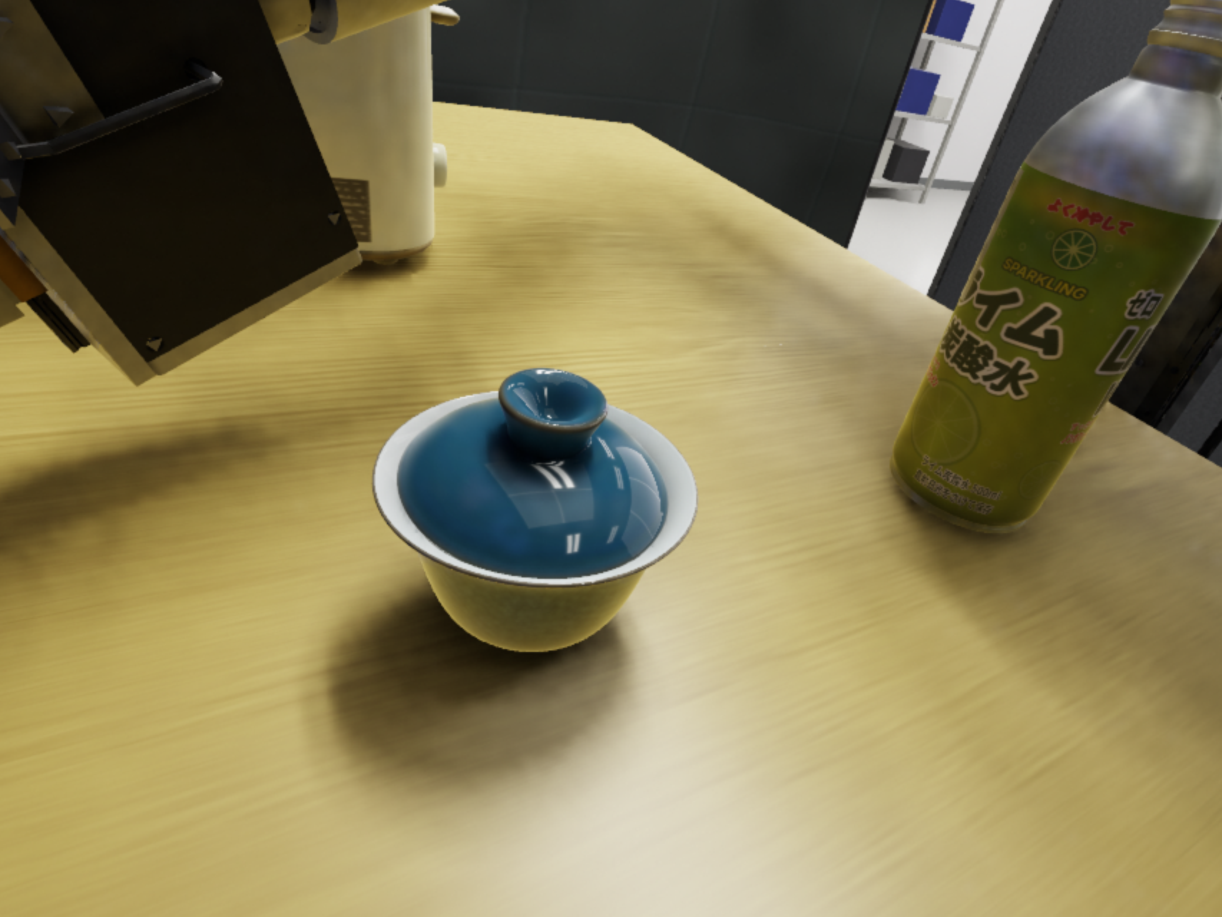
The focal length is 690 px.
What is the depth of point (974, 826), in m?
0.178
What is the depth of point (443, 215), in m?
0.474
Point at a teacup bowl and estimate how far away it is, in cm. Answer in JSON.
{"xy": [489, 596], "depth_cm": 16.3}
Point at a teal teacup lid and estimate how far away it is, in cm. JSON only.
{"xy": [512, 509], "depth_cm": 16.0}
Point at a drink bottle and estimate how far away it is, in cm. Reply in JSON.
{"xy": [1103, 207], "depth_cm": 21.8}
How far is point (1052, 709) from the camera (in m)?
0.215
